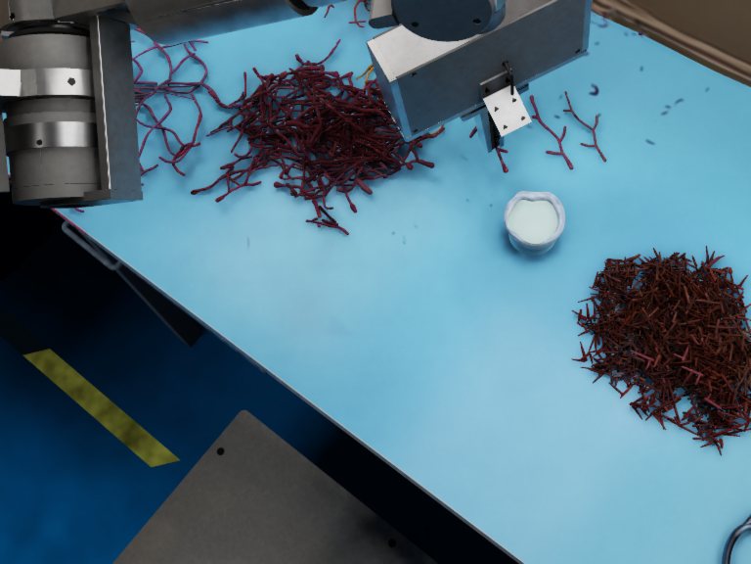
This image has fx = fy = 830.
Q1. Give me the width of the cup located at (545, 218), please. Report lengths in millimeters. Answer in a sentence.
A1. To fit around the cup located at (545, 218), the fingers should spread 53 mm.

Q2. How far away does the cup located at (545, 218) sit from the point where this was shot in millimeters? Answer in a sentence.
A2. The picture puts the cup located at (545, 218) at a depth of 752 mm.

